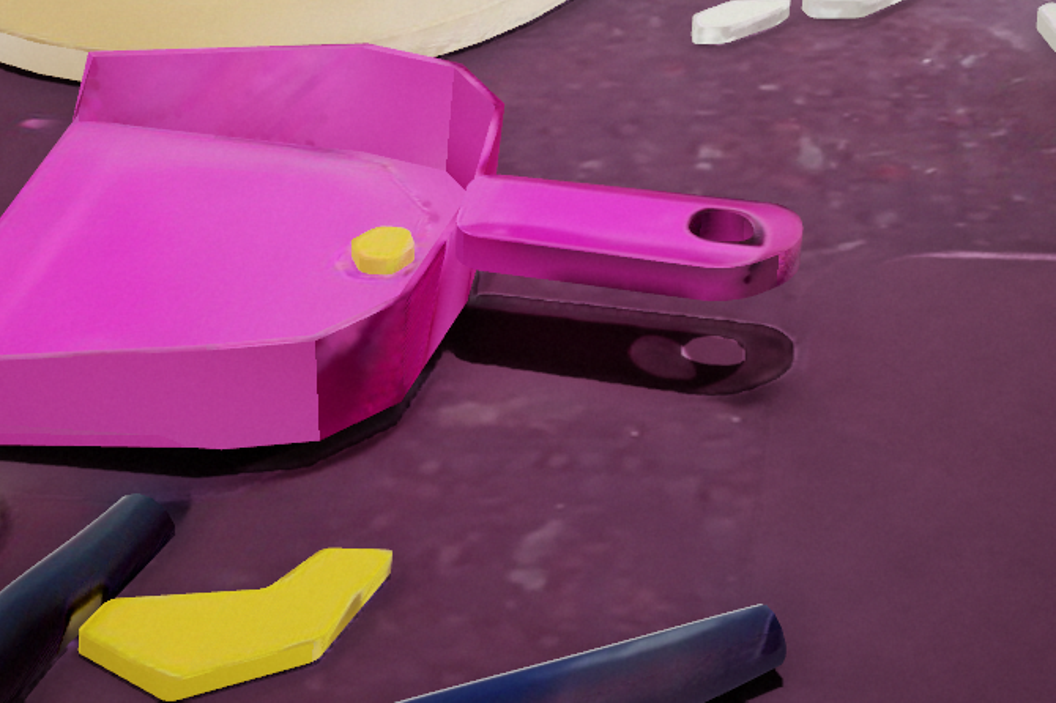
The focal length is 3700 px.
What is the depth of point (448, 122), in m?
0.84
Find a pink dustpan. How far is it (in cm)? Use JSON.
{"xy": [246, 182], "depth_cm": 85.0}
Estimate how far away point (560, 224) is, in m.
0.78
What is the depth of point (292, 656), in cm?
69.6
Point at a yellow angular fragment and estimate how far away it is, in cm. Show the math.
Position in the image: (200, 636)
Edges: (93, 661), (370, 596)
Apparent size = √((370 − 93)² + (661 − 596)²) = 285 px
Actual size ≈ 5.4 cm
Distance from the camera = focal length × actual size ÷ apparent size = 3700 × 5.4 ÷ 285 = 70.1 cm
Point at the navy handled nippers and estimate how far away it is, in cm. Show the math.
Position in the image: (114, 546)
Edges: (6, 587), (64, 648)
Apparent size = √((64 − 6)² + (648 − 587)²) = 84 px
Actual size ≈ 1.6 cm
Distance from the camera = focal length × actual size ÷ apparent size = 3700 × 1.6 ÷ 84 = 70.5 cm
